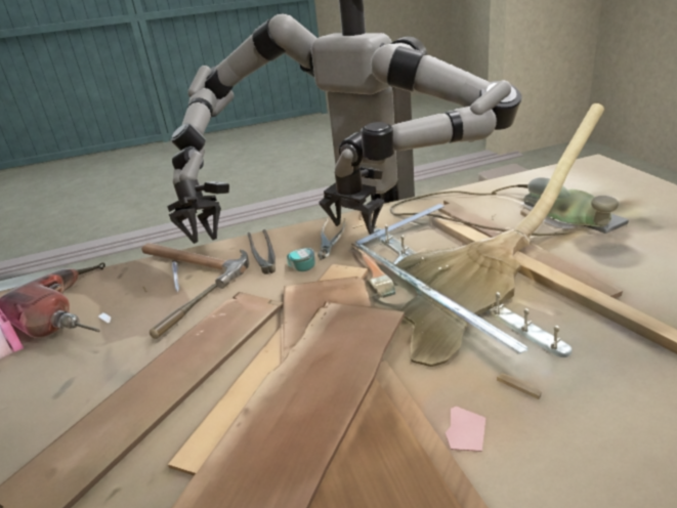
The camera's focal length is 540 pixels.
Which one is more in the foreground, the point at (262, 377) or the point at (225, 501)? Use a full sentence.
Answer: Measured from the camera, the closer of the point at (262, 377) and the point at (225, 501) is the point at (225, 501).
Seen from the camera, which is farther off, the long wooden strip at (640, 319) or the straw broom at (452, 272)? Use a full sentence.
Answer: Of the long wooden strip at (640, 319) and the straw broom at (452, 272), the more remote from the camera is the straw broom.
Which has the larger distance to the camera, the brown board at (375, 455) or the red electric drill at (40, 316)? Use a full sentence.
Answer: Ranking the brown board at (375, 455) and the red electric drill at (40, 316) by depth, the farther comes out as the red electric drill.
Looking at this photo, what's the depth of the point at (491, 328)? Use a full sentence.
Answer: Along the camera's viewing axis, the point at (491, 328) is 94.9cm out.
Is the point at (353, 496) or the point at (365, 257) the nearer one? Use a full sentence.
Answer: The nearer to the camera, of the point at (353, 496) and the point at (365, 257), is the point at (353, 496).
